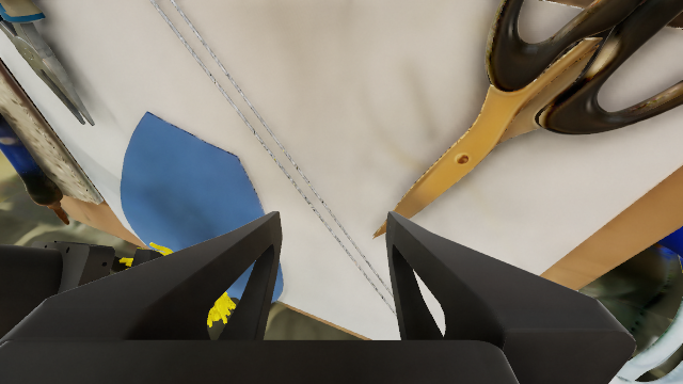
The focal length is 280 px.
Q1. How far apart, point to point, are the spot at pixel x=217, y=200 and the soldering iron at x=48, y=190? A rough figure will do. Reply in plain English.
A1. Looks like 0.23 meters.

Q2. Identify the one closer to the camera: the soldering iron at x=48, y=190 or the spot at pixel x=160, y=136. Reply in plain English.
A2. The spot at pixel x=160, y=136, I think.

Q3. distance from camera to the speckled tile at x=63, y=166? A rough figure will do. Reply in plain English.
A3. I'd say 0.28 meters.

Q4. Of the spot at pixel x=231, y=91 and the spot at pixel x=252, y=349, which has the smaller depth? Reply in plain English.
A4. The spot at pixel x=252, y=349 is closest.

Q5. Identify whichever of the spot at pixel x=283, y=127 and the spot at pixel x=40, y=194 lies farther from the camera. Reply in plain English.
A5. The spot at pixel x=40, y=194 is farther.

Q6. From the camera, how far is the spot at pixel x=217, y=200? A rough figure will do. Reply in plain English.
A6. Maybe 0.24 meters.

